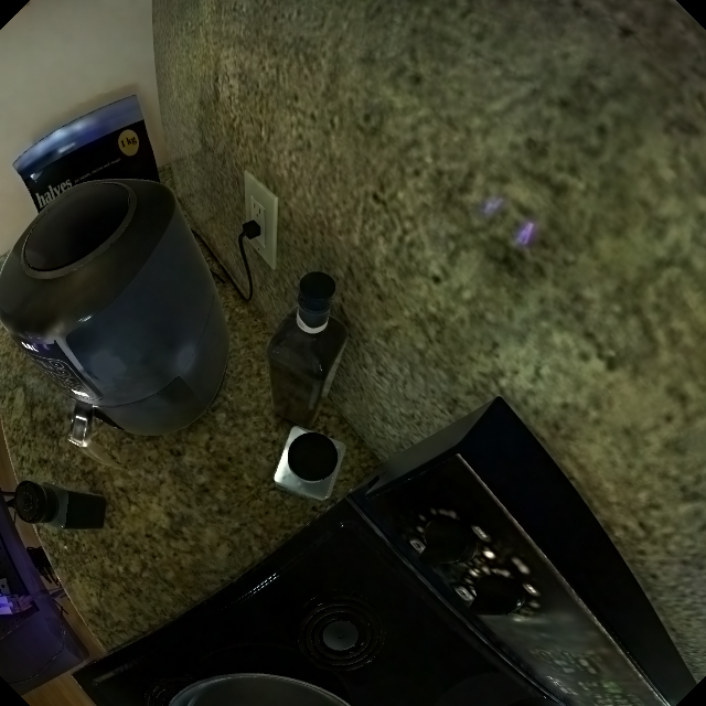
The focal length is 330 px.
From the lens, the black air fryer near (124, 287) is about 23.1 cm away.
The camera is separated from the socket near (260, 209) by 36.0 cm.
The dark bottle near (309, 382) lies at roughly 35.3 cm from the camera.
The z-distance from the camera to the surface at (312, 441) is 34.8 cm.
